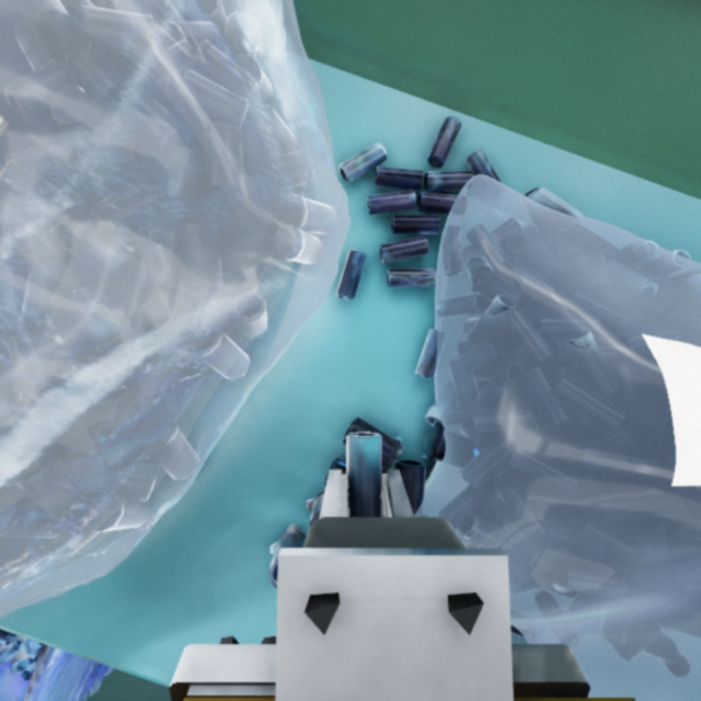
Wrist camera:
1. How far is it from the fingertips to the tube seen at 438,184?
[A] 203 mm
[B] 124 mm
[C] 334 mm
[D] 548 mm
[A] 203 mm
